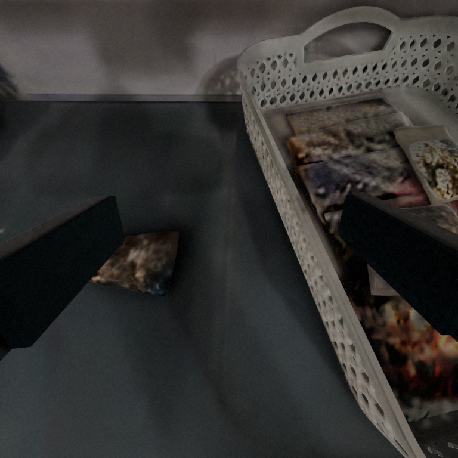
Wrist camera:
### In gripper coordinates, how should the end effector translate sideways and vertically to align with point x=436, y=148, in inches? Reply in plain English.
The in-plane displacement from the gripper axis to point x=436, y=148 amounts to 7.8 inches to the right and 0.6 inches up.

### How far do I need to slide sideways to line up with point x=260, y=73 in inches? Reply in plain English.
The lateral shift required before the jaws line up with point x=260, y=73 is 1.4 inches to the right.

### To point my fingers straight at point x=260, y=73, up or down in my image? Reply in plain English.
From the wrist cam's viewpoint, getting the tool on point x=260, y=73 means going up.

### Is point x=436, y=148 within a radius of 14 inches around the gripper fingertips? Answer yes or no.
yes

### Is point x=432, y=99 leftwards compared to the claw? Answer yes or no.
no

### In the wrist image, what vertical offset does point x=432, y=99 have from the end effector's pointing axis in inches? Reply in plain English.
Measured in the wrist cam image, point x=432, y=99's vertical distance from the end effector's aim line is 2.5 inches up.

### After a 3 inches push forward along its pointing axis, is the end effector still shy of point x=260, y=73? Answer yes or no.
yes

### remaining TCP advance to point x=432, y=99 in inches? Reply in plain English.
The axial distance from the jaws to point x=432, y=99 is 8.7 inches.

